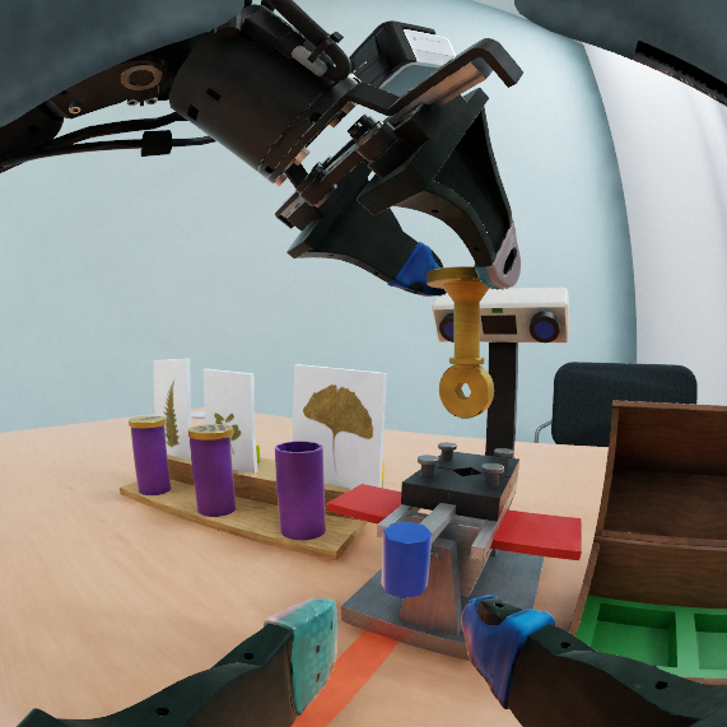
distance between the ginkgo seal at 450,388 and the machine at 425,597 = 10 cm
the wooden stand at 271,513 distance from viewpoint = 30 cm
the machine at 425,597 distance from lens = 15 cm
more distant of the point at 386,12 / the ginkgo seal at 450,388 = the point at 386,12
